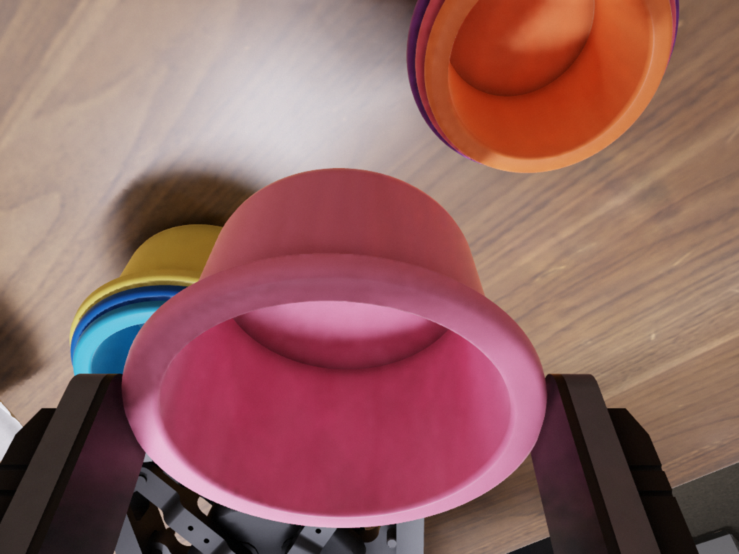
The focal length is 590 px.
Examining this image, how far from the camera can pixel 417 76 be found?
0.493ft

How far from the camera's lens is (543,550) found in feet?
2.227

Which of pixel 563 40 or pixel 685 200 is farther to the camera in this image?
pixel 685 200

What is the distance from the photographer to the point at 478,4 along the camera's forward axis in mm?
167

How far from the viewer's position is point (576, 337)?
27.8 centimetres

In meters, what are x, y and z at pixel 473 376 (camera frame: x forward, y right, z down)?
(0.124, 0.022, 0.021)

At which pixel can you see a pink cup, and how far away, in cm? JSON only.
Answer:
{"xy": [292, 318], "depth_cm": 13.8}

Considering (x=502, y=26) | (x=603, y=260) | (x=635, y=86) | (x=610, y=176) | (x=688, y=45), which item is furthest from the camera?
(x=603, y=260)

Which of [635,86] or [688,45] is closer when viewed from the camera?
[635,86]

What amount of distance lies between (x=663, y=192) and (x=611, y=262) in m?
0.036

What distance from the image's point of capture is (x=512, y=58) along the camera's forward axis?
177mm

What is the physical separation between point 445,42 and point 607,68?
0.172 ft

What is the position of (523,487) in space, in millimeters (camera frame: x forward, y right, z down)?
(362, 95, 130)

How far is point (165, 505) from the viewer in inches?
10.27

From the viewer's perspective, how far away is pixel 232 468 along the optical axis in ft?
0.392

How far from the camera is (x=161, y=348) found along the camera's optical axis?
89 mm

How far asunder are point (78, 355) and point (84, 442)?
0.130m

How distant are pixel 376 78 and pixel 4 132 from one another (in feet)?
0.437
